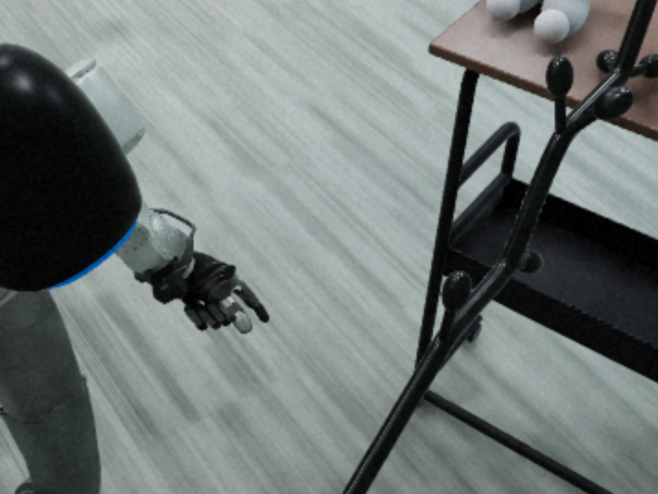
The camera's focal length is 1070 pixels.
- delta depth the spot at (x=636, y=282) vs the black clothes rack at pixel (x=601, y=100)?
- approx. 51 cm
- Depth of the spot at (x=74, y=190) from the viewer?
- approx. 56 cm
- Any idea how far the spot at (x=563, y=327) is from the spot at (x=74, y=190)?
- approx. 112 cm
